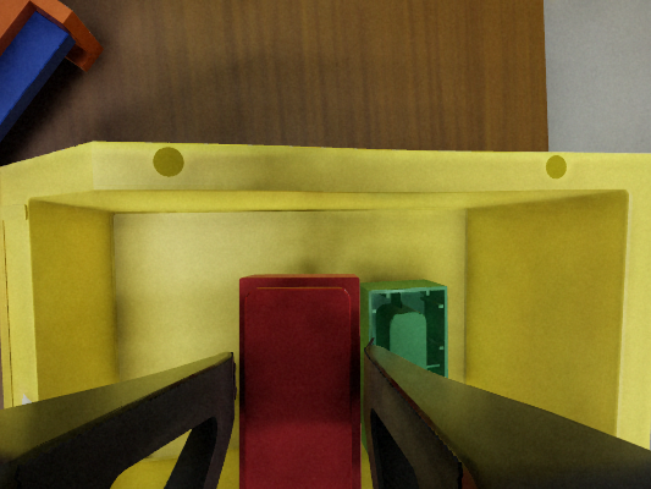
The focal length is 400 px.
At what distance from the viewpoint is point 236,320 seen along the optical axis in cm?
15.6

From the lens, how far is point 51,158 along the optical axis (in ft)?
0.286

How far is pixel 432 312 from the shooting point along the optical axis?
0.512ft

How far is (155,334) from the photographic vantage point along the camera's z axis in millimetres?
151

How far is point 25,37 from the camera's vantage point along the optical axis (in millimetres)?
121

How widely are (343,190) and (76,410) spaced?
5.8 cm

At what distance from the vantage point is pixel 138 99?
149mm

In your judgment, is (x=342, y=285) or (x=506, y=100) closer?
(x=342, y=285)

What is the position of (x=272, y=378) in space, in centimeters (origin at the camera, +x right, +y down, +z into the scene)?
(-1.3, 3.3, 9.8)

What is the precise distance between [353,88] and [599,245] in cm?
10.7

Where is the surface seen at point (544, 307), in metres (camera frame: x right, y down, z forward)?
(0.071, 0.020, 0.127)

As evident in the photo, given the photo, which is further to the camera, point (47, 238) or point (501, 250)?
point (501, 250)

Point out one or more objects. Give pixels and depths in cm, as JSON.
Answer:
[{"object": "long red block", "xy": [319, 319], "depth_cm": 9.8}]

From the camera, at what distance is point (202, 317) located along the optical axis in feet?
0.504

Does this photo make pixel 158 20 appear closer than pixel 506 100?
Yes

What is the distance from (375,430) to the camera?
8.5cm

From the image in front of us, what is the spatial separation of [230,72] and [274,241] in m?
0.067

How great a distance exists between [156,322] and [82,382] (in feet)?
0.104
